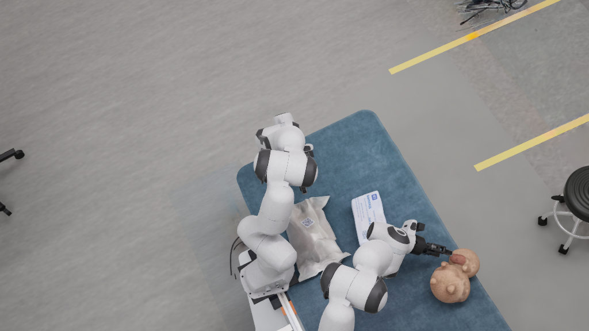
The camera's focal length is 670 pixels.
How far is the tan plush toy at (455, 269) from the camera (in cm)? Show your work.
Actual size ≈ 23.4 cm
Edges: (443, 302), (464, 248)
Apparent size = √((464 - 443)² + (302 - 248)²) = 58 px
Depth = focal length · actual size / apparent size = 670 · 23.4 / 58 = 270.3 cm
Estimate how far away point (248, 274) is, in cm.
266.6
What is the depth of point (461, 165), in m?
3.683
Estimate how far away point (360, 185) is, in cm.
287.6
